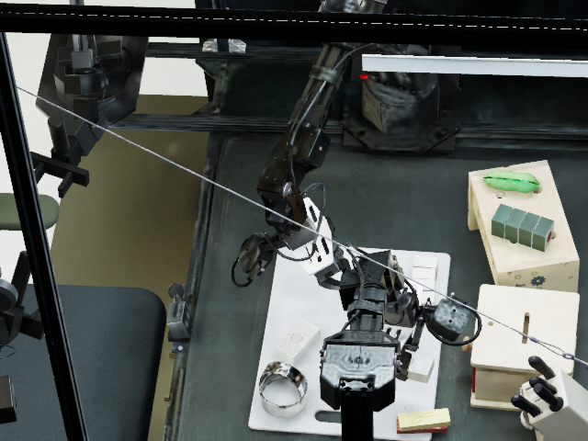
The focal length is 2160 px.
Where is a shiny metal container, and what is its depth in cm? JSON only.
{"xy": [288, 372], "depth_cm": 320.7}
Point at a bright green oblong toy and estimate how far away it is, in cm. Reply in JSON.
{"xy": [514, 186], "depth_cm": 334.0}
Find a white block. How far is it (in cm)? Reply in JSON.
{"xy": [303, 342], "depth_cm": 330.6}
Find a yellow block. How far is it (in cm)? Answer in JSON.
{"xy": [423, 416], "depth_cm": 321.1}
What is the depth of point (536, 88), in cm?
367.3
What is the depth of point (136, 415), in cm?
346.9
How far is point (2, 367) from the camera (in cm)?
353.3
